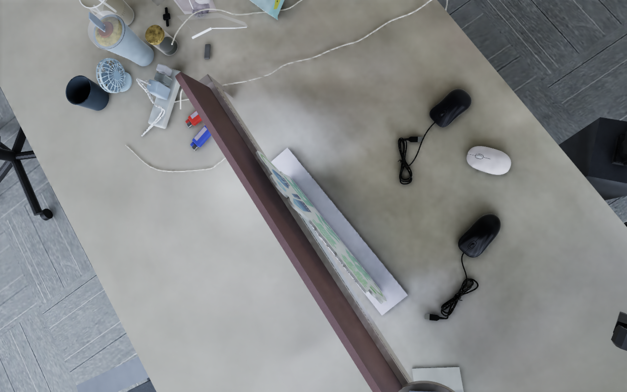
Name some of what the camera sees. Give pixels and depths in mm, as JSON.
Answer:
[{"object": "dark cup", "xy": [96, 98], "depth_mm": 1248}, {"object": "black mouse", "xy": [438, 114], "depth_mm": 1057}, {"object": "white mouse", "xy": [481, 155], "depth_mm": 1019}, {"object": "small glass jar", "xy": [155, 39], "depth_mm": 1188}, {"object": "power strip plugs", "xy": [161, 87], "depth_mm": 1187}, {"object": "small desk fan", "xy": [118, 80], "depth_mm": 1247}]

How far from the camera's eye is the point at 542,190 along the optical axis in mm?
1007

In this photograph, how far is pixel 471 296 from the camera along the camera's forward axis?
1018 millimetres

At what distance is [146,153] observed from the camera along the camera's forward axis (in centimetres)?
125.5

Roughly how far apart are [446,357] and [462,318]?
10.0 centimetres

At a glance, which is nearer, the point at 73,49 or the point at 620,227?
the point at 620,227

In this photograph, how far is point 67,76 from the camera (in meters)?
1.346

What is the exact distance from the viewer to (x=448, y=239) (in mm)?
1043

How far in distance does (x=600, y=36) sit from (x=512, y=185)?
1.125 m

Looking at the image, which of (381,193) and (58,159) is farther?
(58,159)

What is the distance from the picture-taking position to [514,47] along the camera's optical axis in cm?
177.2

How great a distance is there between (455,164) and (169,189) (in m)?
0.776

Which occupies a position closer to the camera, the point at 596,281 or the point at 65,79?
the point at 596,281

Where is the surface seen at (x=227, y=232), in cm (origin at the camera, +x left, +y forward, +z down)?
(23.5, 117.4, 9.8)

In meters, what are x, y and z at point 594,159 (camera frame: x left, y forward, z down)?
(-0.644, 0.991, -0.082)

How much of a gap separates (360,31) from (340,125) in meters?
0.256

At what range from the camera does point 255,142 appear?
1.075 m

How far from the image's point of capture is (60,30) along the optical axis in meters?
1.370
